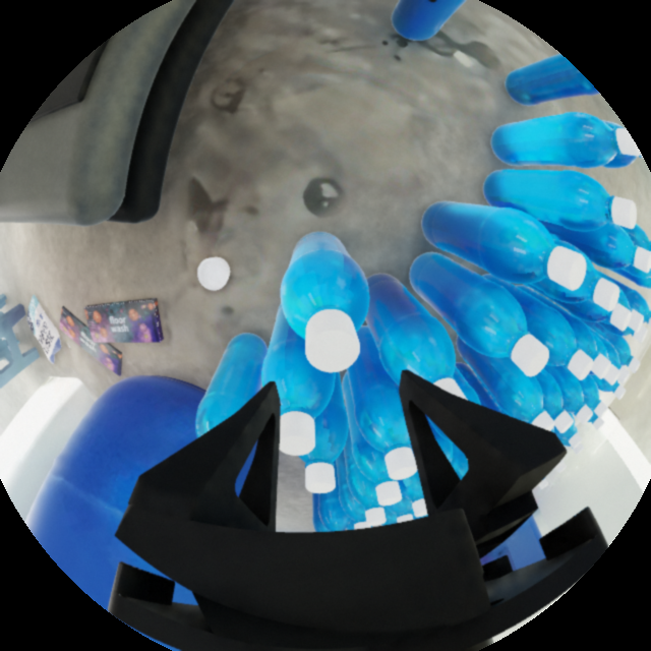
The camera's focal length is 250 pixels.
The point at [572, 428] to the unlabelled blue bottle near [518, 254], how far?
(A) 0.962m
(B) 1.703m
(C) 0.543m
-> C
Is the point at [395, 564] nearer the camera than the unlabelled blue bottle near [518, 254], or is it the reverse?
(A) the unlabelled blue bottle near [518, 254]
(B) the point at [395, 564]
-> B
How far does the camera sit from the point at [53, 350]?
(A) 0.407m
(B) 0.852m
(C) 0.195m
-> A
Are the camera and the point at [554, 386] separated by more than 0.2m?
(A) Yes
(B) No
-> A
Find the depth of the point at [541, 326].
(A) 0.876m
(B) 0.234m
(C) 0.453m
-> B
